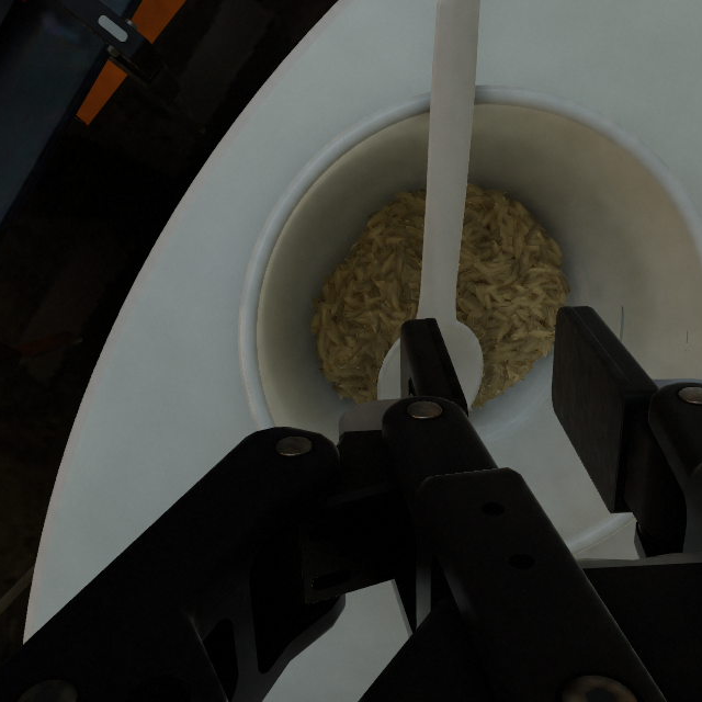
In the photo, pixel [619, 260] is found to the right of the gripper.
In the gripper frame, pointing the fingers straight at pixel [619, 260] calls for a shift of 5.9 centimetres right and 1.4 centimetres down.
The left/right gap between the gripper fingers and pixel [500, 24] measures 2.9 centimetres right.
